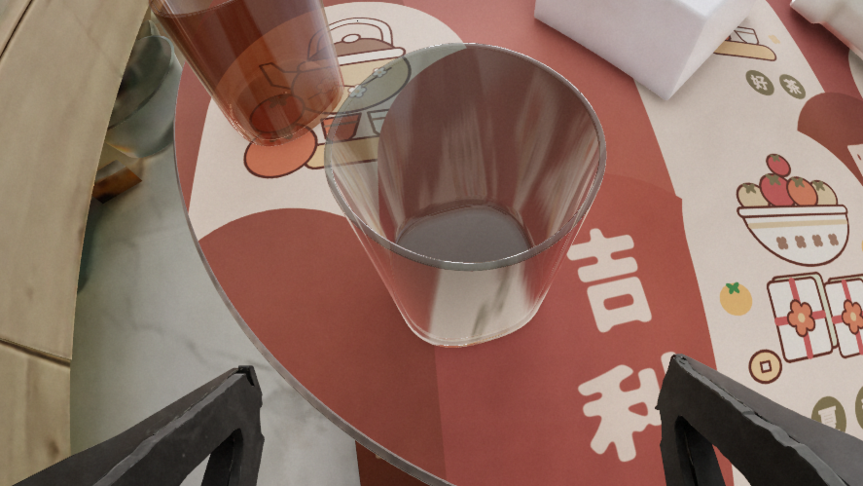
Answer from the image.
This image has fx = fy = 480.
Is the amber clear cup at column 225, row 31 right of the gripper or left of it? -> It's left for the amber clear cup at column 225, row 31.
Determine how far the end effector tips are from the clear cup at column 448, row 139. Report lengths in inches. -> The clear cup at column 448, row 139 is 3.7 inches away.
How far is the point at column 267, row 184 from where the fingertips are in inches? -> 6.4 inches, roughly.
